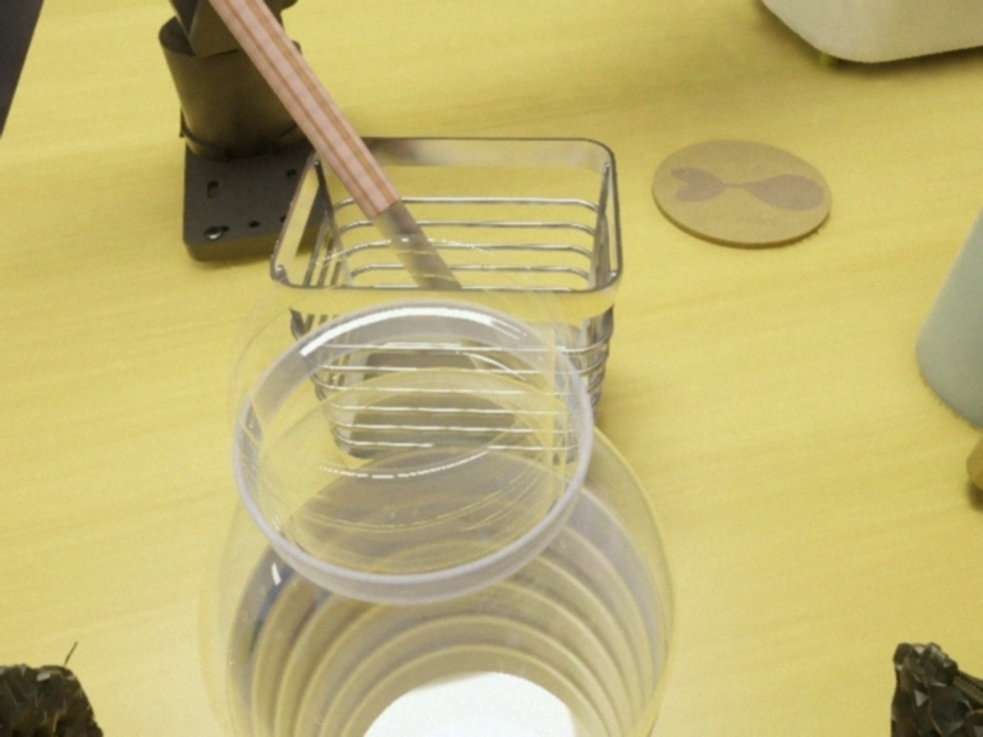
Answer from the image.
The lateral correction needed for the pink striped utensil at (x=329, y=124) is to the left.
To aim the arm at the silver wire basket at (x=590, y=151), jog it 3.6 centimeters right and 2.7 centimeters up.
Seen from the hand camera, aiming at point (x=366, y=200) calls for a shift up.
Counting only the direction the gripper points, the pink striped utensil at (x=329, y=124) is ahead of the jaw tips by 21.5 centimeters.
